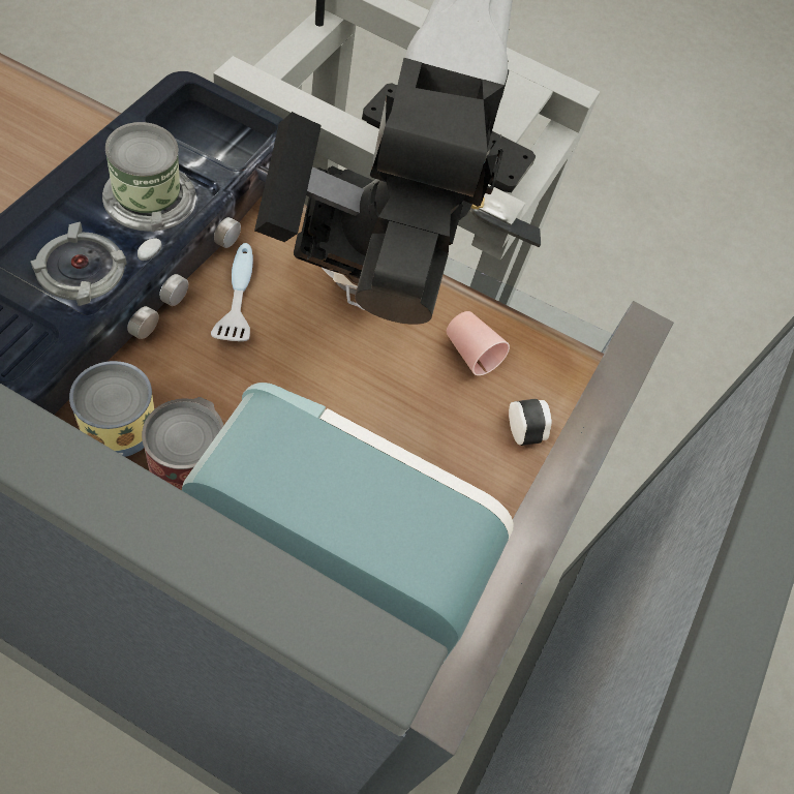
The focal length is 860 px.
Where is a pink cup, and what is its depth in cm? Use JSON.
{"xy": [471, 330], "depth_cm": 80.9}
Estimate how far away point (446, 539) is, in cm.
56.7
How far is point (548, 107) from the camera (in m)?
1.090
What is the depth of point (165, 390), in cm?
76.7
